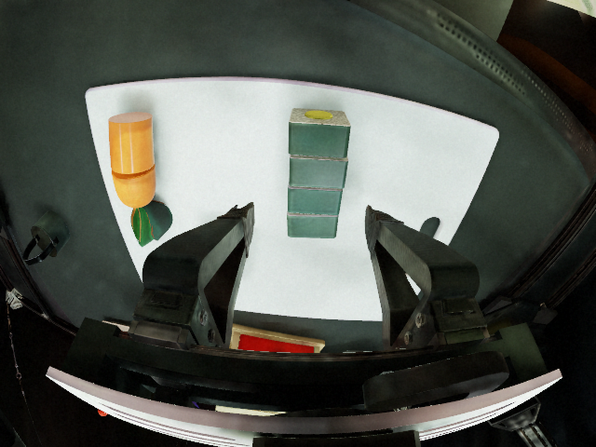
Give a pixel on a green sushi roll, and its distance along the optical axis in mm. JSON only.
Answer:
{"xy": [317, 137], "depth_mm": 152}

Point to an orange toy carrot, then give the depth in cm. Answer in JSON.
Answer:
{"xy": [147, 218], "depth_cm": 21.6}

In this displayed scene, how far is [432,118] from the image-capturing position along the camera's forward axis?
174mm

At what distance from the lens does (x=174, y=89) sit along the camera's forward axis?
0.167m

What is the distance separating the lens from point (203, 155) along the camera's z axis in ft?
0.659

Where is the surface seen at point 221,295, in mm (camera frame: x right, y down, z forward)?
(-33, 31, 109)

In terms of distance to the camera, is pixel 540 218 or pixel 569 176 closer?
pixel 569 176

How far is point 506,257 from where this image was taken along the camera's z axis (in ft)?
0.885

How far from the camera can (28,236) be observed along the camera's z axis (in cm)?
28.7

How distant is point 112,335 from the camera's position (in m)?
0.061

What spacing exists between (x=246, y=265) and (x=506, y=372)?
258 millimetres

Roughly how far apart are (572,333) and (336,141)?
1.908 ft

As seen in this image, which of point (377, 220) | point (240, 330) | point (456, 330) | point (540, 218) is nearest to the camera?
point (456, 330)

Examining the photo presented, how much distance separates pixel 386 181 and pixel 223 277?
0.504 feet

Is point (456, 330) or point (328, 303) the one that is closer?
point (456, 330)

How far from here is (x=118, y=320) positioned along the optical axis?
16.17 inches

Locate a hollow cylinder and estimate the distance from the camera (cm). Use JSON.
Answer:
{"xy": [54, 230], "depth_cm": 24.3}

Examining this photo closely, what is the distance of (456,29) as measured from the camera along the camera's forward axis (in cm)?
13.4

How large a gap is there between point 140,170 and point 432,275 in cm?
19.7

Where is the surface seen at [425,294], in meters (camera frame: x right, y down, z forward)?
(0.040, 0.023, 0.076)
